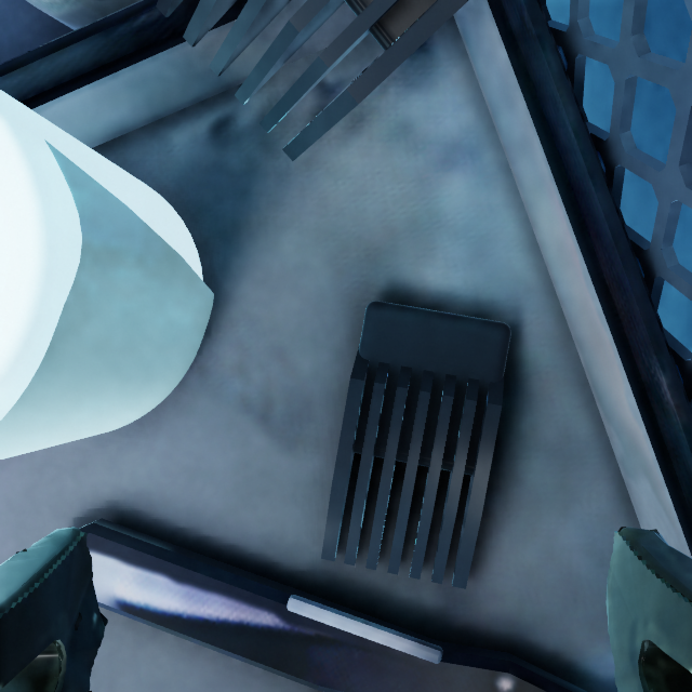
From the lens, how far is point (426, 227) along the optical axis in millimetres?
181

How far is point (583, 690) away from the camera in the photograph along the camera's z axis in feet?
0.565

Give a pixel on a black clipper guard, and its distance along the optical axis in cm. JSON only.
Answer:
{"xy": [421, 386], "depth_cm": 17.0}

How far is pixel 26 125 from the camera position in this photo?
10.9 centimetres

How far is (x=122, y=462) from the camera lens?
0.620 ft

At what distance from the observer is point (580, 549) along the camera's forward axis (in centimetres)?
17.6

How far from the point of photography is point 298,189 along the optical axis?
184mm

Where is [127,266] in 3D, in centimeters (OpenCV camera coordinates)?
(-3.6, -1.3, 12.6)

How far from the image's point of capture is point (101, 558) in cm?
17.9

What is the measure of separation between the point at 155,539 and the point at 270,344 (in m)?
0.055

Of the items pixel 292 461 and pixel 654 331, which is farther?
pixel 292 461

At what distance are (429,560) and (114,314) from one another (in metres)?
0.098

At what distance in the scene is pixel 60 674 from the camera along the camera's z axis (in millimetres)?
89

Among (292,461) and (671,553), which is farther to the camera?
(292,461)

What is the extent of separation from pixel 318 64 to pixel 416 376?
0.075 m

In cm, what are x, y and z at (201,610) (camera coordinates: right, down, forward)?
(-3.3, 6.1, 17.6)

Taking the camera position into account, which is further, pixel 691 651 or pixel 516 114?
pixel 516 114

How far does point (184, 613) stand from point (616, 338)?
114 mm
